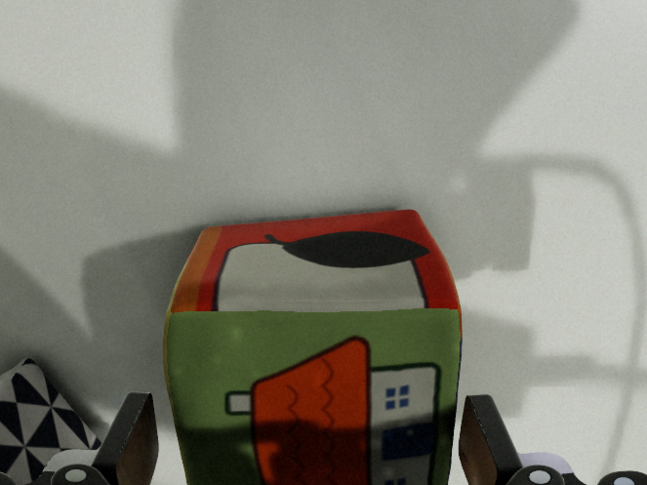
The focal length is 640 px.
Relative to the camera, is the spot at pixel (181, 431) farther off than the spot at pixel (542, 106)? No.
Relative to the camera, is the spot at pixel (381, 279) farther off than the spot at pixel (93, 131)? No.
Relative to the camera, is the spot at pixel (352, 9) farther off than the spot at pixel (383, 298)? Yes.
Is distance camera to the spot at pixel (293, 0) smaller than 0.1 m? No.
Length of the straight line joining the spot at pixel (293, 0) and the spot at pixel (93, 131) in meters? 0.085
Distance from the spot at pixel (383, 298) to the spot at pixel (352, 9) in meters? 0.103
I'd like to know the distance between the spot at pixel (181, 431) and the spot at pixel (542, 106). Use meters. 0.161
